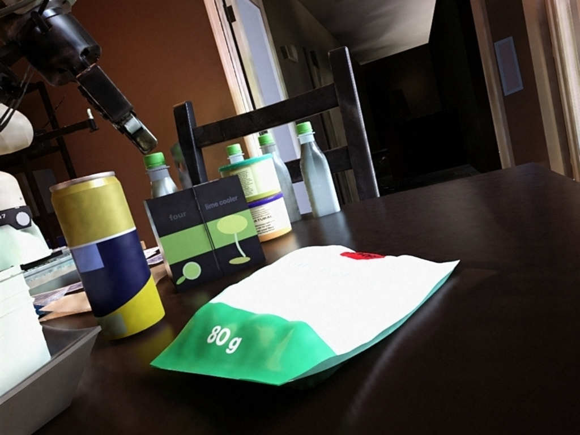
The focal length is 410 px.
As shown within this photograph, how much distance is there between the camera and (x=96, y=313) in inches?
13.89

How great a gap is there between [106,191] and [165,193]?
0.172 m

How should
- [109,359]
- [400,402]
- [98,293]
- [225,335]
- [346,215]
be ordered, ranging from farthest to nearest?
[346,215] → [98,293] → [109,359] → [225,335] → [400,402]

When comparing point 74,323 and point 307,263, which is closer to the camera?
point 307,263

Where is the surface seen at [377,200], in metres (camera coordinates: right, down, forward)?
(0.151, -0.029, 0.703)

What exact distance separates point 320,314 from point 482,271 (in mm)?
137

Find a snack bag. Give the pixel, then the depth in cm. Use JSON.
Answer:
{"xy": [281, 301], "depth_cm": 26.4}

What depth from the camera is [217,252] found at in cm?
48.0

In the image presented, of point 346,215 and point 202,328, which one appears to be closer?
point 202,328

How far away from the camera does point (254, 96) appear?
7.879ft

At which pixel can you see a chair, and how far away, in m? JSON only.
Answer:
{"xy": [247, 122], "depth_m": 0.880}

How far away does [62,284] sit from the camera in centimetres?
76.5

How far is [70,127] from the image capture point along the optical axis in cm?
134.5

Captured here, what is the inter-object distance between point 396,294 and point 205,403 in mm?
131

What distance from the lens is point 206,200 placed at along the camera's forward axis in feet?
1.551

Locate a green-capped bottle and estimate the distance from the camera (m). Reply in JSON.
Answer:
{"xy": [157, 166], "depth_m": 0.516}

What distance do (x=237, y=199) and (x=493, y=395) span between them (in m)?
0.365

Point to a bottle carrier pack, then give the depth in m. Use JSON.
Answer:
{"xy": [207, 242], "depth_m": 0.475}

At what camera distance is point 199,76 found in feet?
7.637

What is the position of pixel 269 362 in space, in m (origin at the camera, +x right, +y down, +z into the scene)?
(-0.010, 0.069, 0.192)

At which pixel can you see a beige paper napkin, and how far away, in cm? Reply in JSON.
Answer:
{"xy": [59, 305], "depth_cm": 51.3}

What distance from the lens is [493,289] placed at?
0.259 meters
